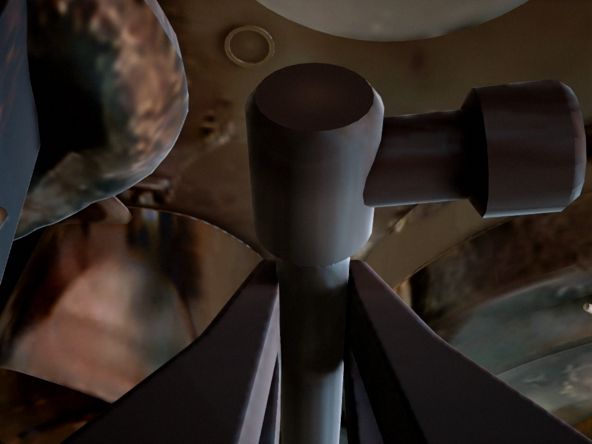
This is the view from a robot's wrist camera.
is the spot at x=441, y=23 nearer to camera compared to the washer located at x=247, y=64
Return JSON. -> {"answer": true}
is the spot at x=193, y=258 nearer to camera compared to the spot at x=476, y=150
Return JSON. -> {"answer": false}
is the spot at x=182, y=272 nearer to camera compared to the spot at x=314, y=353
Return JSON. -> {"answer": false}
